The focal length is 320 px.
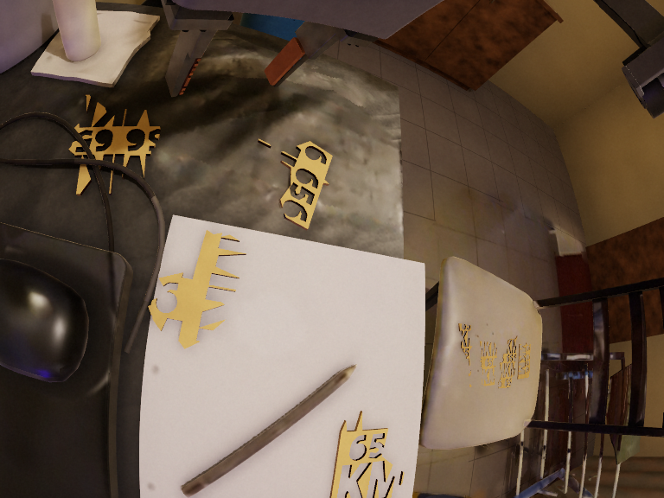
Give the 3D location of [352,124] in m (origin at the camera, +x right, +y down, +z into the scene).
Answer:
(0.019, -0.116, 0.279)

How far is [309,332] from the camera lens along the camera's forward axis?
20.5 cm

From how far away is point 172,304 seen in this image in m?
0.176

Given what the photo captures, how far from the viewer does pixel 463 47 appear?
151.3 centimetres

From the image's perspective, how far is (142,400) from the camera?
15.1 centimetres

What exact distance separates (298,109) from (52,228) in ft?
0.725

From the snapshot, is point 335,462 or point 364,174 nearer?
point 335,462

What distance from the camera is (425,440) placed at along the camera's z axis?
0.551 meters

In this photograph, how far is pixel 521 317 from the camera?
0.739 meters

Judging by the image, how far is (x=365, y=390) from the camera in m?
0.208

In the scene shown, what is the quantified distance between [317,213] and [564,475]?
159.3cm

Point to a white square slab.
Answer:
(112, 60)

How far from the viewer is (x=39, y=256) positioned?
5.14 inches

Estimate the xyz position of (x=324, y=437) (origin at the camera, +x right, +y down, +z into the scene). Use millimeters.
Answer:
(-5, 127, 187)

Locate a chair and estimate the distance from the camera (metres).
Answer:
(506, 311), 0.718 metres

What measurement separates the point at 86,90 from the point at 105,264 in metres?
0.166

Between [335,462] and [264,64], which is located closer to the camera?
[335,462]

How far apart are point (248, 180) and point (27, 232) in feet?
0.531

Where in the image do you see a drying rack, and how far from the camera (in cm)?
[542,483], 93.9 cm

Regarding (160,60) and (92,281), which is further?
(160,60)
